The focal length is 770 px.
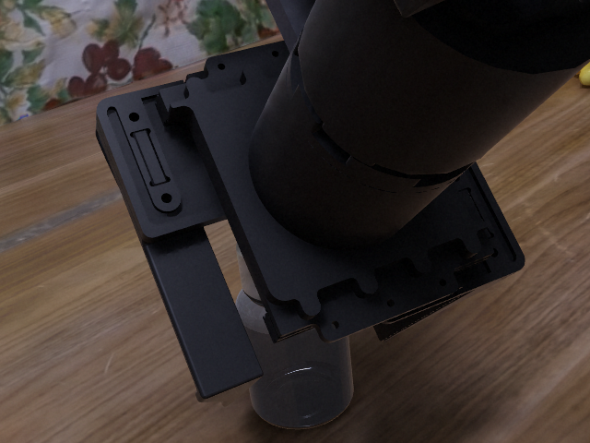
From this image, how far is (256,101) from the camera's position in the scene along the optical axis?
0.811ft

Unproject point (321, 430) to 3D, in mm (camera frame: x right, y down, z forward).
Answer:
(11, 87, 324)

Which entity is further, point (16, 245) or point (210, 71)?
point (16, 245)

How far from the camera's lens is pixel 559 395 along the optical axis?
32.8cm

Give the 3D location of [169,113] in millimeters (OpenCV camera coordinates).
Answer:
(-39, -34, 242)

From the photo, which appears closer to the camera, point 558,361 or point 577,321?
point 558,361

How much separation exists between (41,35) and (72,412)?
0.54 metres

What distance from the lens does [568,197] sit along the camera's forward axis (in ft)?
1.62

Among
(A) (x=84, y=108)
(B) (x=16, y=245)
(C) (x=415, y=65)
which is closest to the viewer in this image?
(C) (x=415, y=65)

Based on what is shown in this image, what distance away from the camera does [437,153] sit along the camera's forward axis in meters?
0.18

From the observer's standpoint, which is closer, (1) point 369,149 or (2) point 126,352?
(1) point 369,149

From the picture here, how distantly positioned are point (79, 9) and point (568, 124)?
507 mm

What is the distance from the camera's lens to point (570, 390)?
0.33 m

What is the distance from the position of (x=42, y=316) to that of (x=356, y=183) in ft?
0.96

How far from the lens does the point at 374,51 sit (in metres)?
0.15

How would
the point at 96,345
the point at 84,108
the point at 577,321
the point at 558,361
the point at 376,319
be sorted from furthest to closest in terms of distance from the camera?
the point at 84,108, the point at 96,345, the point at 577,321, the point at 558,361, the point at 376,319

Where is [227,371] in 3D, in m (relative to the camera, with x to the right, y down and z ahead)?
(-0.021, 0.046, 0.237)

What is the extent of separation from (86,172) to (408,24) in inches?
20.67

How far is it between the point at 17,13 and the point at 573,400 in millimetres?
658

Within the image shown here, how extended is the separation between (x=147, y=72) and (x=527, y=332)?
2.102 ft

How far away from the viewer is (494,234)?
274 mm

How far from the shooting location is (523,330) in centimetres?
37.1

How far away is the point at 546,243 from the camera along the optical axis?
1.458ft
